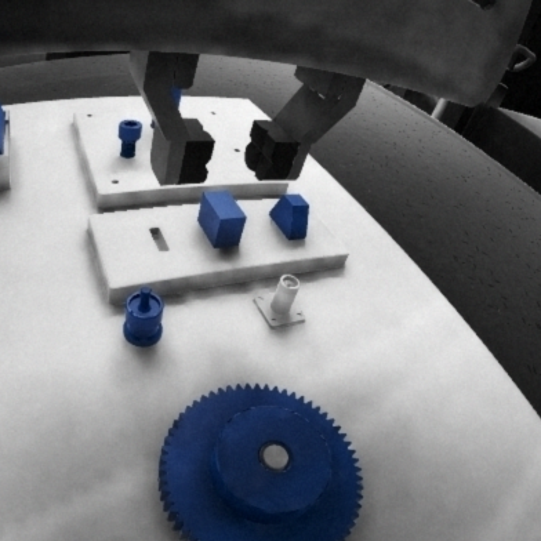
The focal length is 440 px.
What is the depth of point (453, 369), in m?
0.19
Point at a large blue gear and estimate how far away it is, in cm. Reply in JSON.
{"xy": [227, 428], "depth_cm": 11.8}
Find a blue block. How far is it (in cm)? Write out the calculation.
Pixel: (296, 222)
Opposite edges: (280, 198), (306, 232)
Size in the image = √((306 − 280)² + (232 − 198)²) = 43 px
Actual size ≈ 2.1 cm
Depth = focal length × actual size / size in the image = 440 × 2.1 / 43 = 21.5 cm
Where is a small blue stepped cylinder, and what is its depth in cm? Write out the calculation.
Pixel: (134, 327)
Opposite edges: (125, 316), (162, 318)
Size in the image = √((162 − 125)² + (318 − 316)²) = 37 px
Actual size ≈ 1.3 cm
Depth = focal length × actual size / size in the image = 440 × 1.3 / 37 = 15.5 cm
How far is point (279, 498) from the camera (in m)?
0.11
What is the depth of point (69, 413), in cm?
12.7
